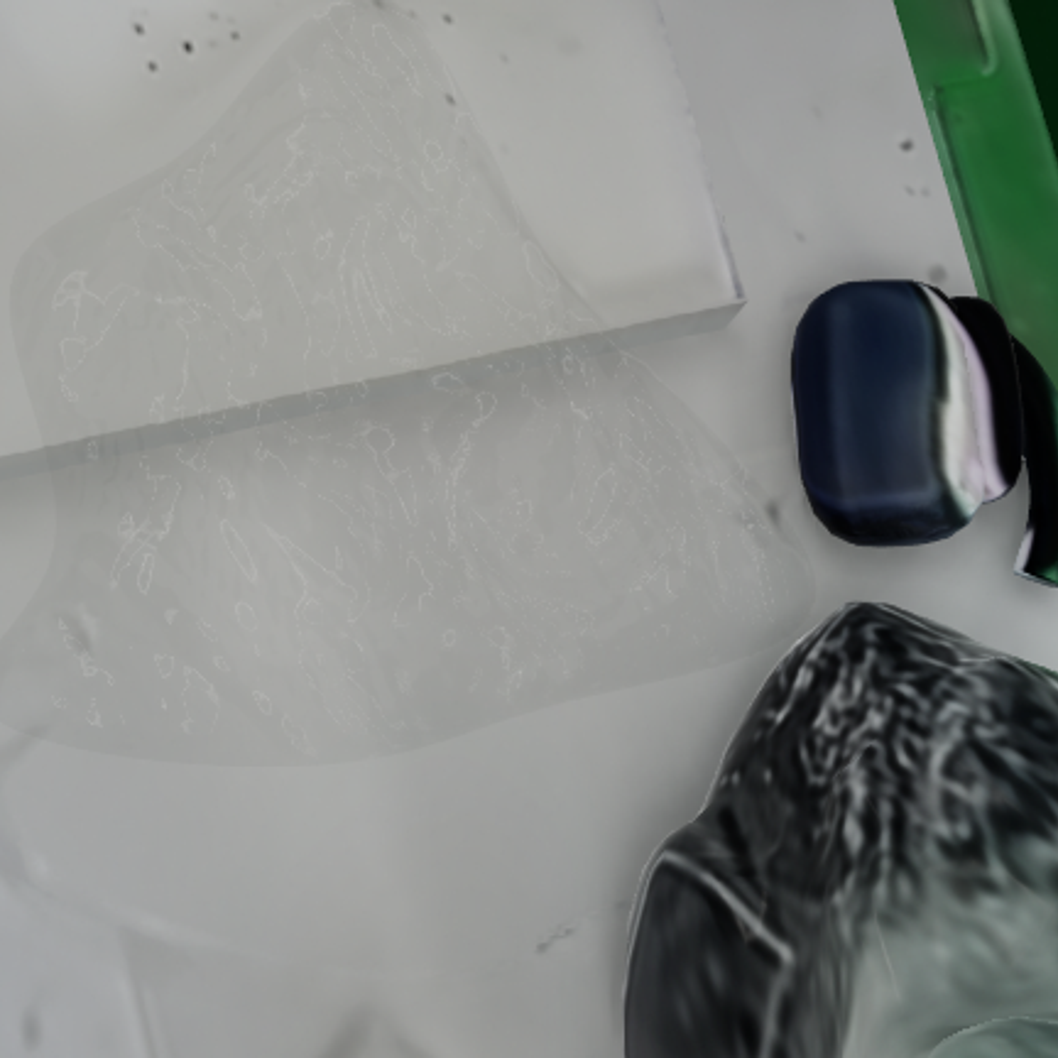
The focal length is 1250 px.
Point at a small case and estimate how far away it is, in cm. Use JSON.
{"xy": [941, 410], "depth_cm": 29.8}
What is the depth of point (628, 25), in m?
0.305
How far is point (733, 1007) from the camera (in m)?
0.245
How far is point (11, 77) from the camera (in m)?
0.282
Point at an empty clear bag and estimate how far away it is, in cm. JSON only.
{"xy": [309, 451], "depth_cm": 27.0}
